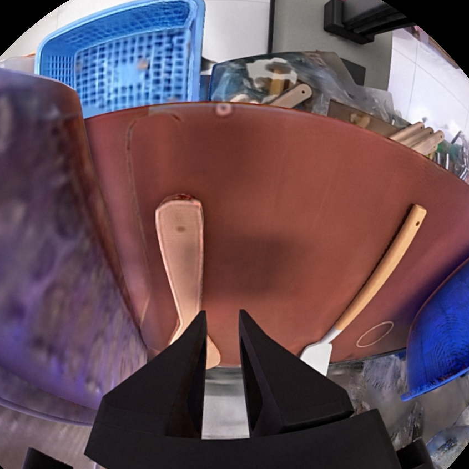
Query: Check the distance from my fingertips to the wooden rice paddle seen at (176, 230).
Result: 67 millimetres
Query: Check the distance from my fingertips to the solid spatula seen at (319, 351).
Result: 252 millimetres
Query: Check the distance from my fingertips to the spot at (439, 294).
Result: 296 millimetres
Query: Check the distance from my fingertips to the spot at (65, 100).
Result: 152 millimetres
Query: Check the distance from my fingertips to the spot at (102, 282).
Result: 92 millimetres
